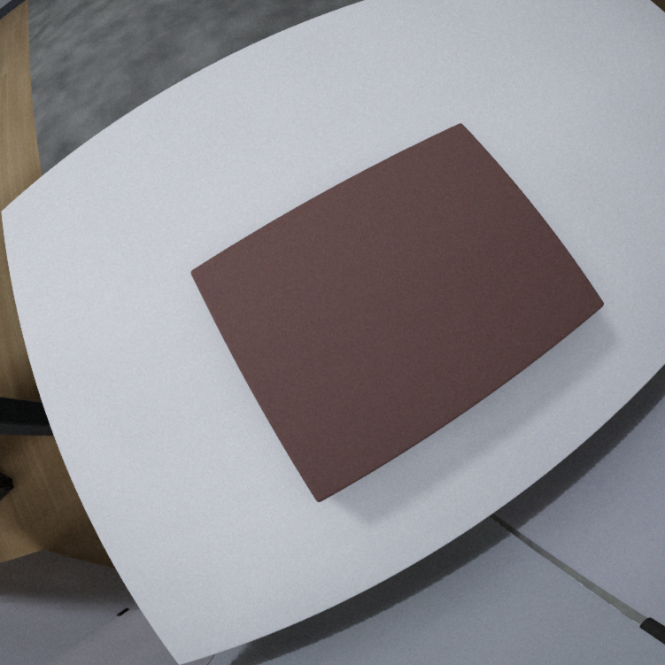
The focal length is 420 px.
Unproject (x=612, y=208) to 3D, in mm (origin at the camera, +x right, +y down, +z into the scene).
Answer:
(315, -137, 378)

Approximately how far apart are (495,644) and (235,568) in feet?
0.77

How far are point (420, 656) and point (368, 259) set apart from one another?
32.5 cm

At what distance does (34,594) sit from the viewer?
0.69 metres

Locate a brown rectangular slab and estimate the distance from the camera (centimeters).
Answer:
(394, 303), 33.0 centimeters

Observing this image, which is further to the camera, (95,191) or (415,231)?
(95,191)

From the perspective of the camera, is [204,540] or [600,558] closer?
[600,558]

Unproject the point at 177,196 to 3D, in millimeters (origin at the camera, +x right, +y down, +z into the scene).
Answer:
(-172, -149, 420)

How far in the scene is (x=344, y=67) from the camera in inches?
17.41

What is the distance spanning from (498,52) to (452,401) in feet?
1.52

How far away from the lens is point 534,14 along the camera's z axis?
0.45 meters

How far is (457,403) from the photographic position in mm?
310

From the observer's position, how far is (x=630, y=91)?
1.349 ft

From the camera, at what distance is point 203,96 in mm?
450

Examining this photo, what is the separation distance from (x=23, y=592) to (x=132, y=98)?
1.71m

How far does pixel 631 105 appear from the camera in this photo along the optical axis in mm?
406

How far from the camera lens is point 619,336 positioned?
1.149 ft

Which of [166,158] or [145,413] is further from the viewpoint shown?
[166,158]
